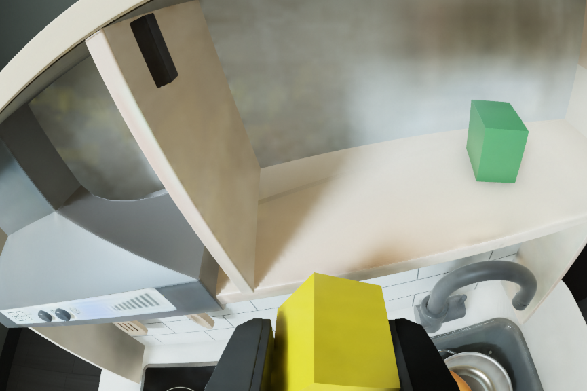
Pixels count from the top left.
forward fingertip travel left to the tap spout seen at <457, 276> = 13.9 cm
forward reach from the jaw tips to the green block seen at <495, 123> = 8.0 cm
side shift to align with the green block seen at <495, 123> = right 9.1 cm
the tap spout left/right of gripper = right
